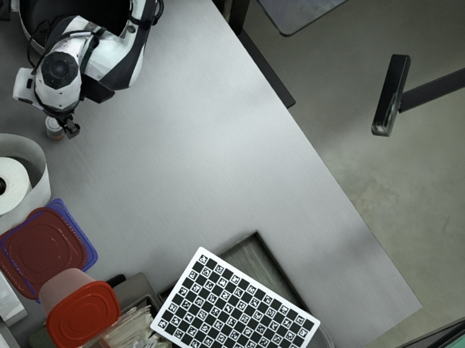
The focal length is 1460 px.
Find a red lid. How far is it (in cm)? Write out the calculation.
Location: (48, 231)
Endpoints: (7, 277), (72, 228)
Size in the image = sqrt((72 - 7)^2 + (277 - 228)^2) = 81 px
Real size ≈ 17.0 cm
Depth = focal length * real size / size in the image = 1460 * 17.0 / 81 = 306.4 cm
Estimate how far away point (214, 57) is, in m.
3.284
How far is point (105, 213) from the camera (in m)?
3.191
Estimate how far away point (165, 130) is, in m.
3.240
